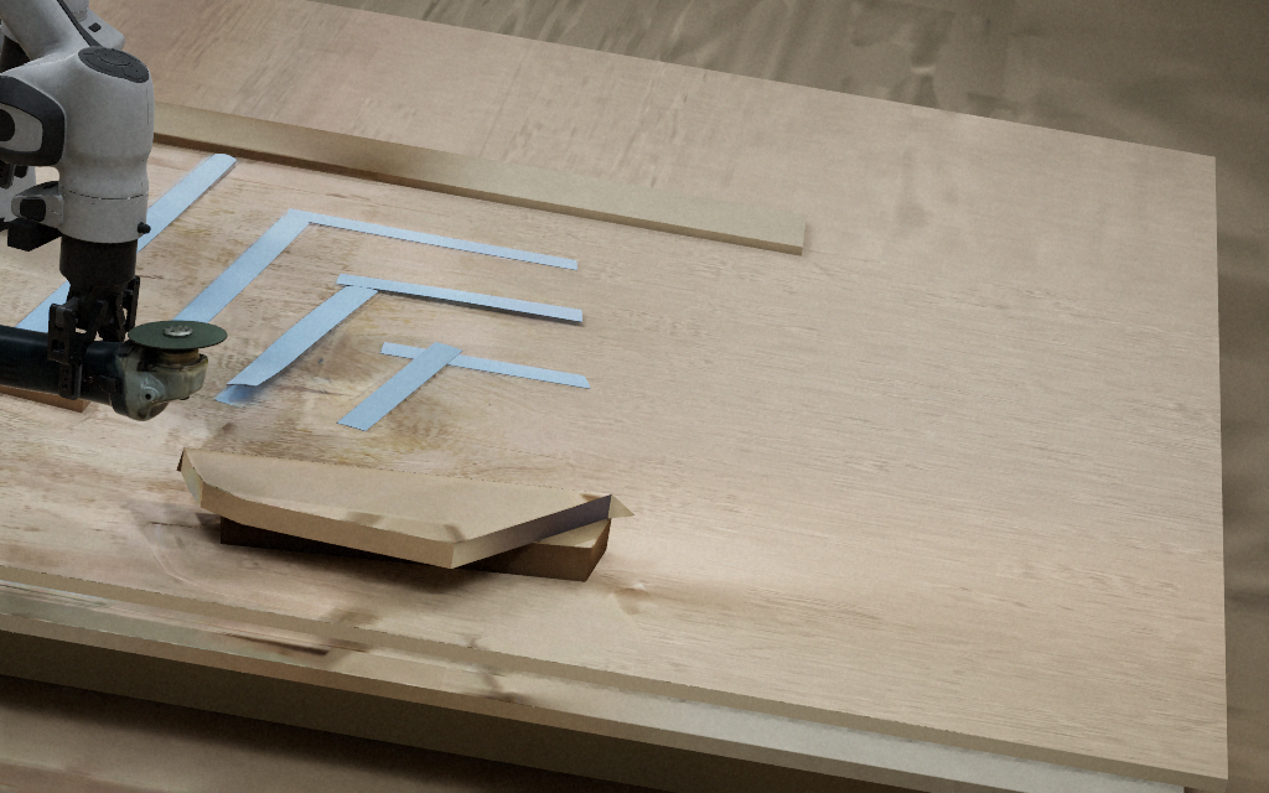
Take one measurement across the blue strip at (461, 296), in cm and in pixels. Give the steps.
Real size ≈ 29.4 cm
Endpoints: (338, 277), (582, 316)
Size in pixels = √((582 - 338)² + (316 - 277)²) = 247 px
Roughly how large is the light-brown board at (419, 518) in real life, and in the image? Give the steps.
Real size ≈ 42.9 cm
Endpoints: (192, 494), (608, 539)
Size in pixels = √((608 - 192)² + (539 - 494)²) = 418 px
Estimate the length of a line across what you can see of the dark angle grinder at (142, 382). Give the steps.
Real size ≈ 10.3 cm
Endpoints: (130, 417), (165, 320)
Size in pixels = √((165 - 130)² + (417 - 320)²) = 103 px
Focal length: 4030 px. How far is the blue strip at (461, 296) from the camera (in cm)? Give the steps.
Distance from the camera = focal length · real size / size in pixels = 4030 · 29.4 / 247 = 479.7 cm
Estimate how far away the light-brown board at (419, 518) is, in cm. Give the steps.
Distance from the camera = focal length · real size / size in pixels = 4030 · 42.9 / 418 = 413.6 cm
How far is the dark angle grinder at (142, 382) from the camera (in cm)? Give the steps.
Distance from the camera = focal length · real size / size in pixels = 4030 · 10.3 / 103 = 403.0 cm
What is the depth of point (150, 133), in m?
3.919
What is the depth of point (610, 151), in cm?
539.0
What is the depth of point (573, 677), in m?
3.948
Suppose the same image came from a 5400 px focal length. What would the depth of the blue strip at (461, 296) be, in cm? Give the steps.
Distance from the camera = focal length · real size / size in pixels = 5400 · 29.4 / 247 = 642.8 cm
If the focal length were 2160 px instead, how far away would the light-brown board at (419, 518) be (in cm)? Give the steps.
Distance from the camera = focal length · real size / size in pixels = 2160 · 42.9 / 418 = 221.7 cm
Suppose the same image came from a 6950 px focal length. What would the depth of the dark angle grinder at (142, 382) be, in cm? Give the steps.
Distance from the camera = focal length · real size / size in pixels = 6950 · 10.3 / 103 = 695.0 cm
